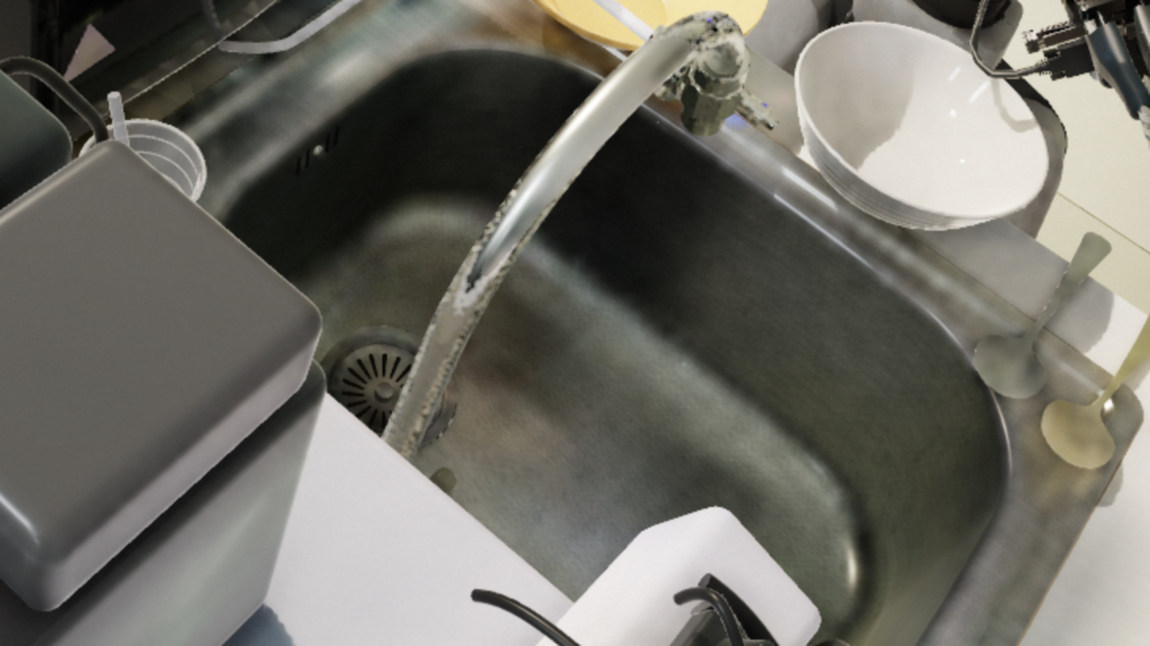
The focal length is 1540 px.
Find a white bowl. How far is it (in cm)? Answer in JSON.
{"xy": [890, 105], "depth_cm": 106.3}
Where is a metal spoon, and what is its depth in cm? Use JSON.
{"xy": [1087, 430], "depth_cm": 92.9}
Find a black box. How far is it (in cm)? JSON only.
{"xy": [146, 468], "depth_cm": 33.6}
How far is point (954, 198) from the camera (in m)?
1.019
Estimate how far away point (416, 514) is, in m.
0.540
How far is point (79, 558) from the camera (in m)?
0.332
